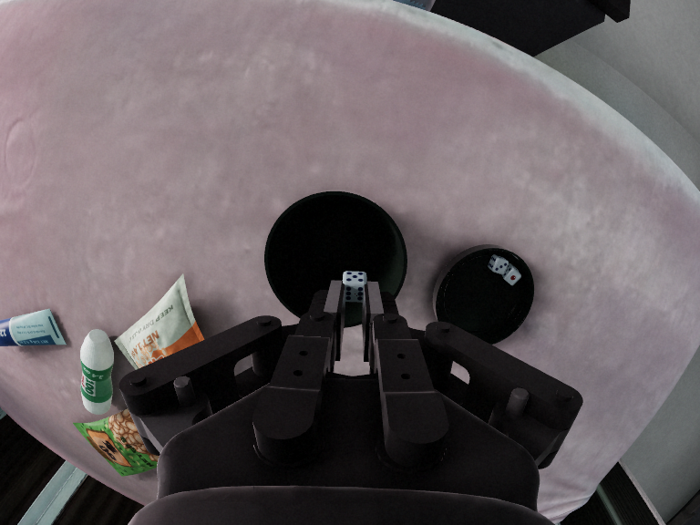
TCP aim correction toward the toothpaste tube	Left: 16.0 in; down: 3.9 in.
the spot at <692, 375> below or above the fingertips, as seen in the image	Below.
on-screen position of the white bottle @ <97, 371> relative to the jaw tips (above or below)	Below.
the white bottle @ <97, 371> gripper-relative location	Left: 10.0 in; down: 4.5 in; forward: 2.3 in.
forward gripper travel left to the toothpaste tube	2.9 in.
